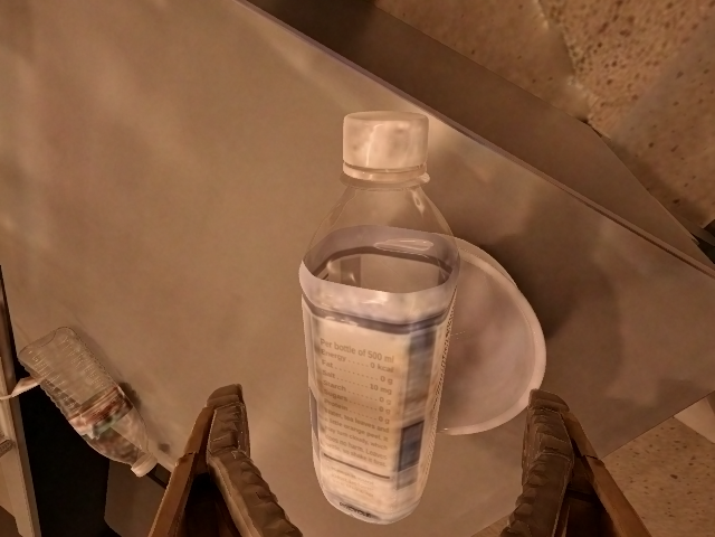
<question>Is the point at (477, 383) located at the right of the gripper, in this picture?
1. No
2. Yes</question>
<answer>2</answer>
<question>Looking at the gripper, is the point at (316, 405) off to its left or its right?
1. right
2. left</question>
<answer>2</answer>
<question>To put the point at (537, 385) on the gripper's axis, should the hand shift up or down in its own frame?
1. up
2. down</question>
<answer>2</answer>
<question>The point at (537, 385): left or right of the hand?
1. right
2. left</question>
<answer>1</answer>
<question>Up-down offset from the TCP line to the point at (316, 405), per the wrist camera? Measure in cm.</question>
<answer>down: 0.9 centimeters</answer>
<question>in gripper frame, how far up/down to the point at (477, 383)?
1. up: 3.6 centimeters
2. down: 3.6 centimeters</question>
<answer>2</answer>
